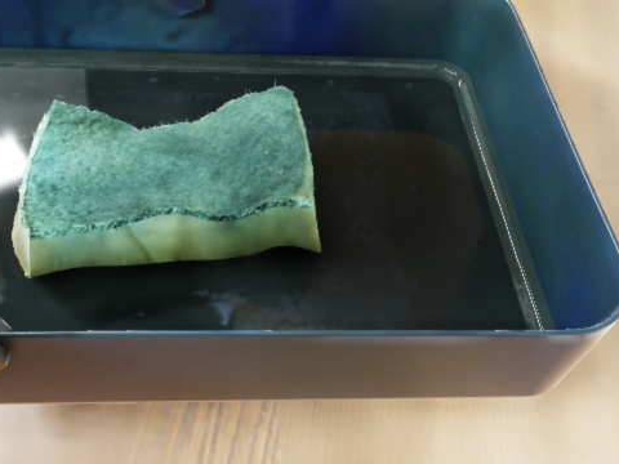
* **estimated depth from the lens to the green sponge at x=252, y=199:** 27.2 centimetres.
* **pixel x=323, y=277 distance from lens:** 28.3 centimetres.
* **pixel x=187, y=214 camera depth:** 27.2 centimetres.
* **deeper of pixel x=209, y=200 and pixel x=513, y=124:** Pixel x=513, y=124.
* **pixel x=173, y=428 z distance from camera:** 29.0 centimetres.
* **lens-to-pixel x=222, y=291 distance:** 27.5 centimetres.
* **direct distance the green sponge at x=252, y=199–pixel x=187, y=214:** 2.1 centimetres.
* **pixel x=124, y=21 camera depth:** 34.7 centimetres.
